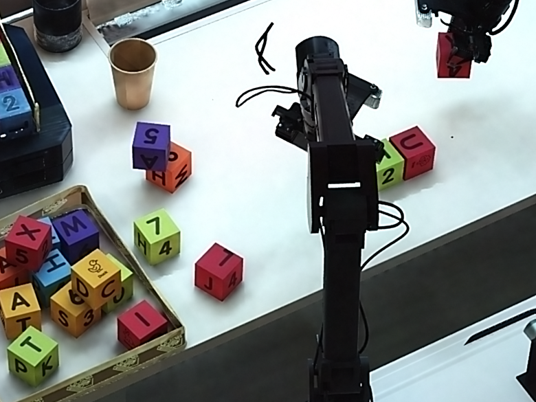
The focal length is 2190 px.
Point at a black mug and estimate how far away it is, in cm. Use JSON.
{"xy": [58, 12], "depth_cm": 340.5}
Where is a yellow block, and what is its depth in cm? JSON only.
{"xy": [95, 276], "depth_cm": 302.9}
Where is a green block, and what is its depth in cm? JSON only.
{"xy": [29, 350], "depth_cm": 299.9}
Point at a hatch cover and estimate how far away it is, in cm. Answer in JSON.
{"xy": [124, 1], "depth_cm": 354.1}
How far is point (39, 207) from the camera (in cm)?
319.8
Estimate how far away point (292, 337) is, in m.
4.012
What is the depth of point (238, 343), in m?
4.001
